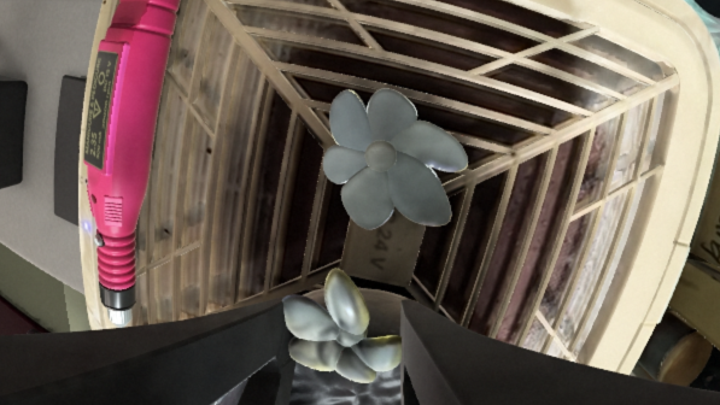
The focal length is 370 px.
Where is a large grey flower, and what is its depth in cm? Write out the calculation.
Pixel: (386, 145)
Endpoints: (323, 160), (466, 155)
Apparent span = √((466 − 323)² + (160 − 155)²) = 143 px
Physical span ≈ 3.9 cm
Depth = focal length × physical span / apparent span = 370 × 3.9 / 143 = 10.1 cm
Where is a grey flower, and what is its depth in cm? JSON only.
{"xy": [343, 303], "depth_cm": 6.7}
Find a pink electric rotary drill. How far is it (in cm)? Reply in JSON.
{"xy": [121, 153], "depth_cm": 8.6}
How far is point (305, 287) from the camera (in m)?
0.113
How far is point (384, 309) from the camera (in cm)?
8.9
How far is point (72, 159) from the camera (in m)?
0.369
